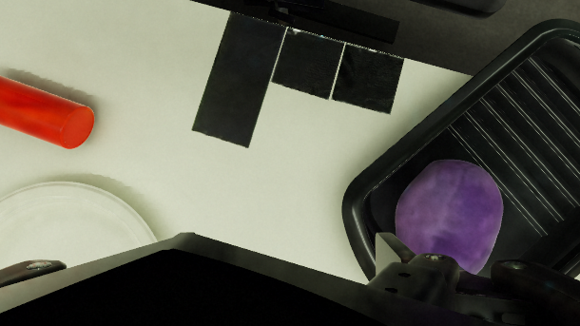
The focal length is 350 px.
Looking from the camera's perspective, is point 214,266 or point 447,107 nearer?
point 214,266

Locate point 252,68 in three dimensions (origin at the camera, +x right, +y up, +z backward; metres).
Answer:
(-0.031, 0.080, -0.284)

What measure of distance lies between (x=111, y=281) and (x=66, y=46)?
341 mm

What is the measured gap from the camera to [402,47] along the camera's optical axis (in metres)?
1.020

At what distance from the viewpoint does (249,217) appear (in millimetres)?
291

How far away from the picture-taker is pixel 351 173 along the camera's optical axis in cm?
28.4

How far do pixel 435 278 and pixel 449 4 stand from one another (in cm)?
33.0

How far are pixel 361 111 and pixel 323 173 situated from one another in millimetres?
60

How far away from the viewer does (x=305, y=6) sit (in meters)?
0.406

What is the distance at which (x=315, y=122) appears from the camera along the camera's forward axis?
11.16 inches

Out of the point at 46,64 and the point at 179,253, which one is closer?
the point at 179,253

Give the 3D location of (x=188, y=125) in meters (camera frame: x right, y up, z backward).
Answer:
(-0.083, 0.033, -0.289)

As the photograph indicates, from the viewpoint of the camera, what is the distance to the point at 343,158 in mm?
284

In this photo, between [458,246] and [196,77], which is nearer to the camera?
[458,246]

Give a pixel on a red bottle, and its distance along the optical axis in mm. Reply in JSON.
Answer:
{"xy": [4, 105], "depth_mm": 260}

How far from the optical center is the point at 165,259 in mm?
21

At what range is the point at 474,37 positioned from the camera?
1.006 meters

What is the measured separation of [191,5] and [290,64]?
0.325 ft
